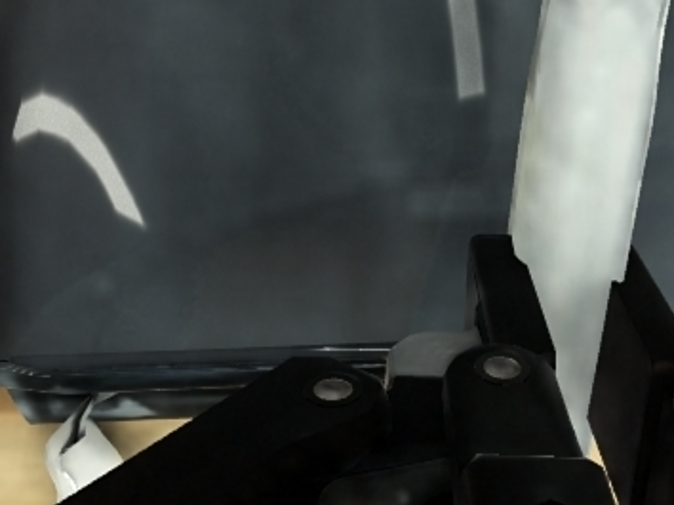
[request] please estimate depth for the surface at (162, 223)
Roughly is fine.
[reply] 8 inches.
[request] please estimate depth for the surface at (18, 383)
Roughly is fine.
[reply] 9 inches.
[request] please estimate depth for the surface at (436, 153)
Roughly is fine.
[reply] 7 inches.
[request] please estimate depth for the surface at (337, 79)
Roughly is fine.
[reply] 7 inches.
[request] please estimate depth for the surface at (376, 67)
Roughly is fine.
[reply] 7 inches.
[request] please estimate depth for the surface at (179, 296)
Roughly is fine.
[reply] 8 inches.
